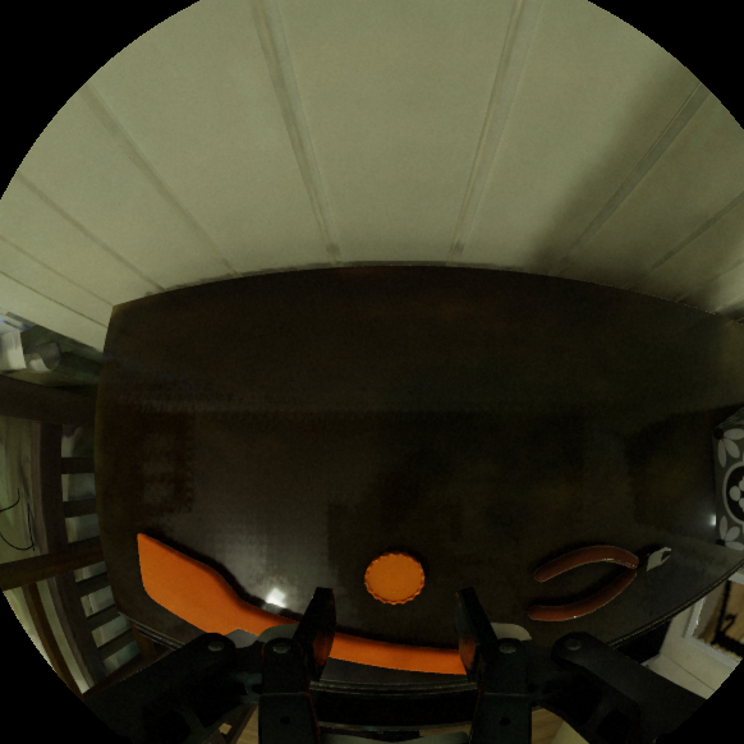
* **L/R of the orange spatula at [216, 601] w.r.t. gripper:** Left.
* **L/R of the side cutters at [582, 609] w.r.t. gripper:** Right.
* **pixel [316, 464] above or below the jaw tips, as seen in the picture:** Above.
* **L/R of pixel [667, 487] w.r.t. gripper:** Right.
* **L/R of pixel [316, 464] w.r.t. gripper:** Left.
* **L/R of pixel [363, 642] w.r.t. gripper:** Left.
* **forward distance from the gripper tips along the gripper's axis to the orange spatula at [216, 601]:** 3.0 centimetres.
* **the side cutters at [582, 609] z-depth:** 12.9 centimetres.
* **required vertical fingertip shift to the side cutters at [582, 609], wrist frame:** 4.4 centimetres down.
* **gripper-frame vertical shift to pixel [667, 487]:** 2.3 centimetres up.
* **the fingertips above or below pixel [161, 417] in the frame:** Below.
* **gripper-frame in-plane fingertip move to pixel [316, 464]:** 4.2 centimetres left / 5.5 centimetres up.
